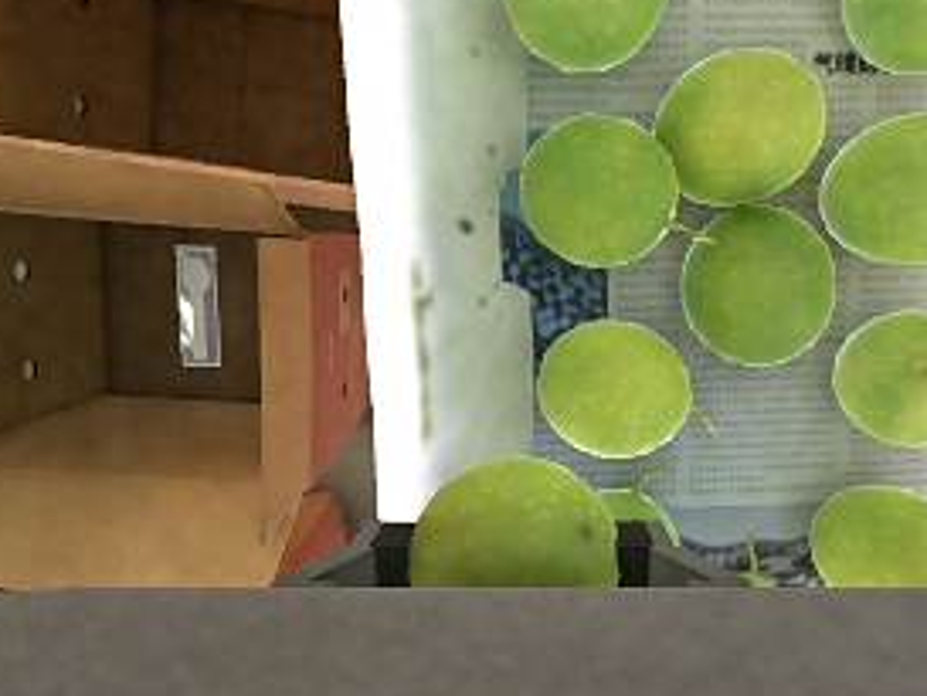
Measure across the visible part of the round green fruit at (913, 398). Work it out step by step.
Physical span ≈ 5.2 cm
Edges: (913, 308), (913, 448)
Span in pixels = 448 − 308 = 140 px
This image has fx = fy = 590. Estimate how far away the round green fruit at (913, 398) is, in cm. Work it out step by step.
Depth = focal length × physical span / span in pixels = 590 × 5.2 / 140 = 21.9 cm
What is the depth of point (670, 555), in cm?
13.8
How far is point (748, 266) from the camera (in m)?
0.202
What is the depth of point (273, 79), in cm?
54.1
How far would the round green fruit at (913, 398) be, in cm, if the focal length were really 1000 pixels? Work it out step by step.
Depth = focal length × physical span / span in pixels = 1000 × 5.2 / 140 = 37.1 cm
